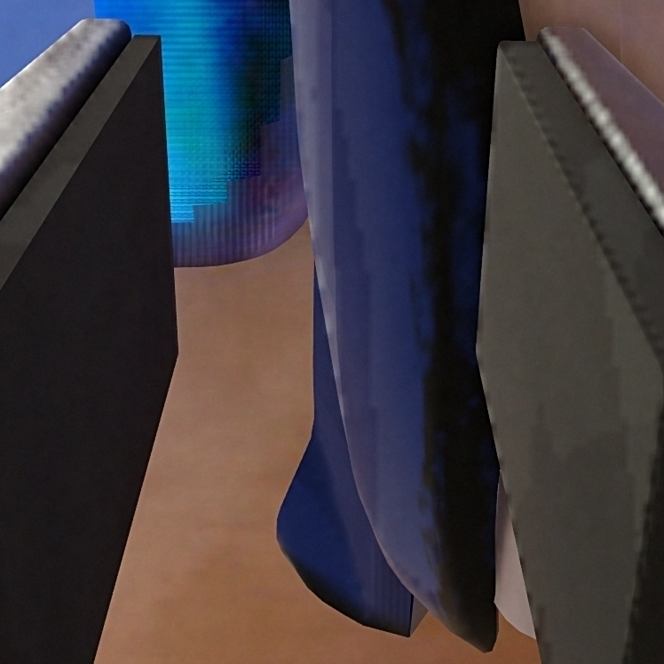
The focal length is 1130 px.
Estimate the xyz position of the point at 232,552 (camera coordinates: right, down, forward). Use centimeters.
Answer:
(-3.4, 7.6, 39.7)

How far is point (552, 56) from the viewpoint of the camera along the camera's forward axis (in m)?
0.080

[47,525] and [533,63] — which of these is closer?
[47,525]

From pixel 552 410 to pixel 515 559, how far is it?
0.054 meters

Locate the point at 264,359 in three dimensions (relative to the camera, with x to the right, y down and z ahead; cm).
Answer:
(-2.4, 0.9, 39.4)

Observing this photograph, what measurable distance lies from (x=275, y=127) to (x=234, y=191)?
0.056 ft

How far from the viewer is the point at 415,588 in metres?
0.144

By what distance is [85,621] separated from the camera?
65mm

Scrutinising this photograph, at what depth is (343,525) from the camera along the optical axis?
18.9cm

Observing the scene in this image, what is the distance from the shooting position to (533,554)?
2.73 inches

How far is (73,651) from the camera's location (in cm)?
6.2

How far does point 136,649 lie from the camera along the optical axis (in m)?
0.396

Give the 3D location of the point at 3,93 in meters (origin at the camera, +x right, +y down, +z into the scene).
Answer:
(-0.020, -0.014, 0.068)

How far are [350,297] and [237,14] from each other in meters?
0.065

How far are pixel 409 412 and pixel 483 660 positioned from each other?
31.0cm

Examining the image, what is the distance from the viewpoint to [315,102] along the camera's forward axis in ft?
0.425

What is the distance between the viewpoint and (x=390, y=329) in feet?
0.389

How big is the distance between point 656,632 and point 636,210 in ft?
0.066

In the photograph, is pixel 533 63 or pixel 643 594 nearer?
pixel 643 594

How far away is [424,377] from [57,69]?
0.175 ft
